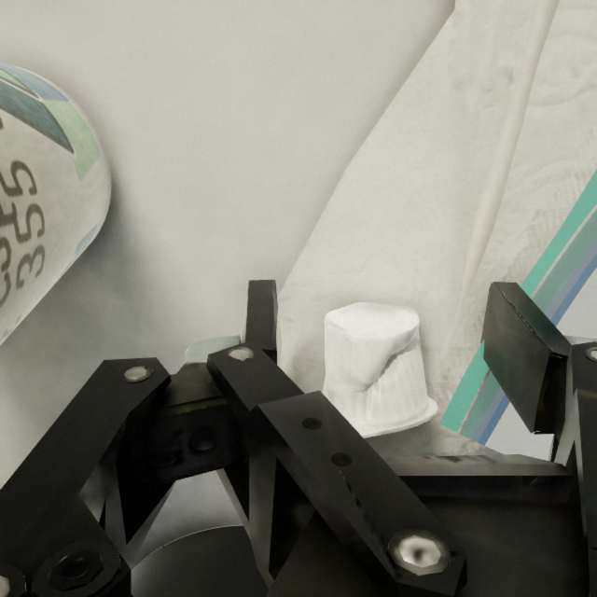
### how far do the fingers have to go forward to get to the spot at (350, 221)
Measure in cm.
Close to 1.6 cm.

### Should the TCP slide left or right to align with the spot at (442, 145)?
Right, no doubt.

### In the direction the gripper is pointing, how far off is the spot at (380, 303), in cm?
It's 1.2 cm.

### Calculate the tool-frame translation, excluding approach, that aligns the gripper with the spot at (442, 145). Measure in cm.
Aligning the claw with the spot at (442, 145) in the tool frame takes 1.7 cm to the right and 4.1 cm up.

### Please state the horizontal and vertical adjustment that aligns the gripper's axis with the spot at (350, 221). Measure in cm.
You'd move 0.6 cm to the left and 2.0 cm up.

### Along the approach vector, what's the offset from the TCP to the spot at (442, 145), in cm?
Roughly 1.3 cm ahead of the tips.

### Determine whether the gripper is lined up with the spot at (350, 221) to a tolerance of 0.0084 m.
no

